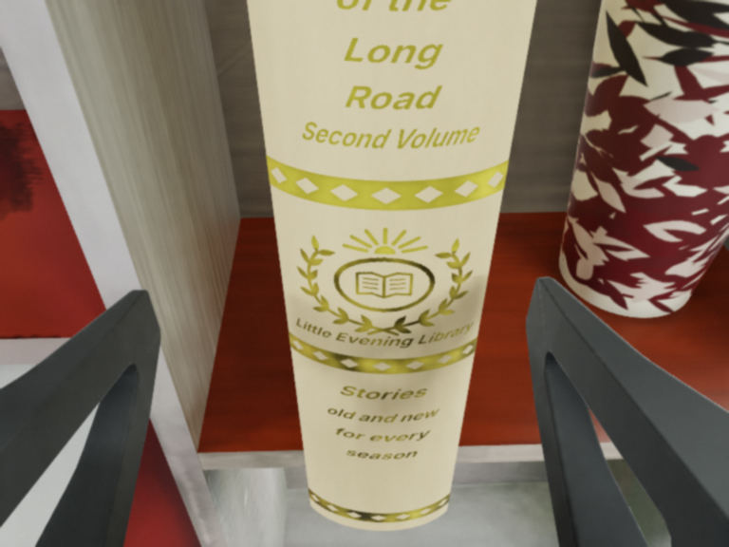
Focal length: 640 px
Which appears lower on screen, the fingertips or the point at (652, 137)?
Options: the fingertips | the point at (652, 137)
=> the fingertips
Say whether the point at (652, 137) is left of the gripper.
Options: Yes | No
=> No
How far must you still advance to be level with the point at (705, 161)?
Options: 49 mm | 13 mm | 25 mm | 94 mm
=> 94 mm
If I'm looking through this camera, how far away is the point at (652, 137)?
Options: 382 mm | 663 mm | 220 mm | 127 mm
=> 220 mm
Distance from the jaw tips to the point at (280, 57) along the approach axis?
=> 9 mm.
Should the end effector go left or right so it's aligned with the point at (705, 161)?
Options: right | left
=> right
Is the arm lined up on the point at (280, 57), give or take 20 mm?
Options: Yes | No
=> No
